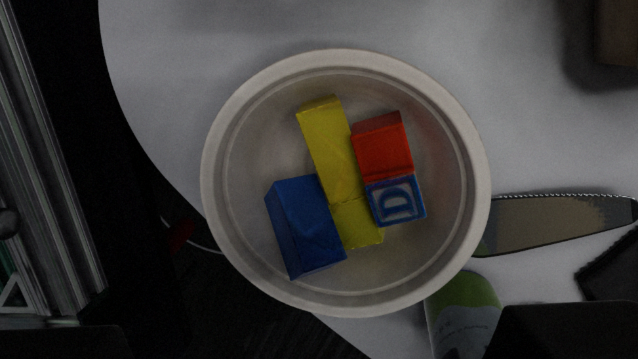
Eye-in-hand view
Input: Tell me how far into the scene the letter block at pixel column 400, row 197 sits, measured from the camera. (in mm) Tell me briefly.
Output: Close to 208 mm.
Input: quick q: the metal cake server at pixel column 526, row 228 under 190 mm from the cam?
Output: no
Input: Compute the depth of the spot at column 33, row 174 in camera coordinates. (in mm) Tell me briefly.
Output: Looks like 251 mm.
